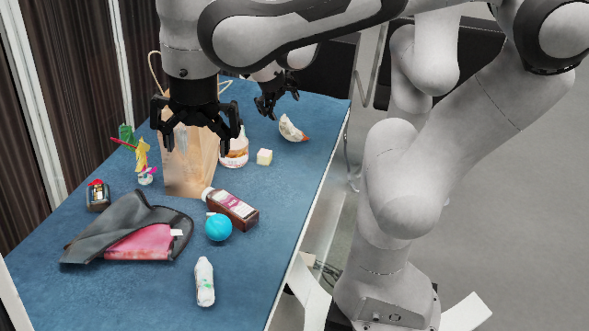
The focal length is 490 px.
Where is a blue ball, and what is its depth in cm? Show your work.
Position in the image: (213, 227)
Edge pixels: (204, 227), (231, 227)
Size in pixels = 231 − 204 = 27 px
True size ≈ 6.2 cm
Distance = focal length × true size / size in pixels = 490 × 6.2 / 27 = 112.5 cm
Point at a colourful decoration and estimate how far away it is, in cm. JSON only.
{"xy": [127, 141], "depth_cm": 121.1}
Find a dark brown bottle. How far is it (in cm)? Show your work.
Position in the image: (218, 202)
Edge pixels: (207, 193), (255, 224)
Size in pixels = √((255 − 207)² + (224 − 193)²) = 57 px
True size ≈ 14.5 cm
Distance = focal length × true size / size in pixels = 490 × 14.5 / 57 = 124.6 cm
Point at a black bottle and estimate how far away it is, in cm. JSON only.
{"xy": [94, 203], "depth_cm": 116.9}
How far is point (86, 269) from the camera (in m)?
1.047
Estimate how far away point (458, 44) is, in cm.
193.6
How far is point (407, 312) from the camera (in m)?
0.931
